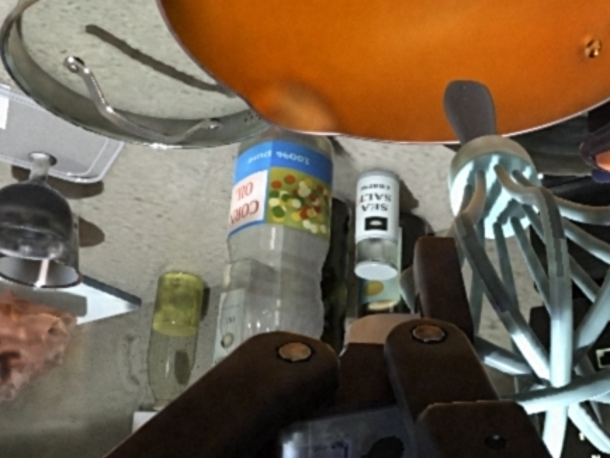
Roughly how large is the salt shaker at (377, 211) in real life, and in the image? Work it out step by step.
True size ~ 10.9 cm
Endpoints: (376, 279), (378, 170)
Apparent size = sqrt((378 - 376)**2 + (279 - 170)**2) = 109 px
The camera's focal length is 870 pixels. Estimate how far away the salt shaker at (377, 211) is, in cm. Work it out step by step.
Depth = focal length * true size / apparent size = 870 * 10.9 / 109 = 87.0 cm
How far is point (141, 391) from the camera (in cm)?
121.0
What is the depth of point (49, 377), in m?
1.351
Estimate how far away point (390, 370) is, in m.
0.116
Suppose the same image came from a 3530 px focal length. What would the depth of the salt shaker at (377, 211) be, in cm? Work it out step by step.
Depth = focal length * true size / apparent size = 3530 * 10.9 / 109 = 353.0 cm
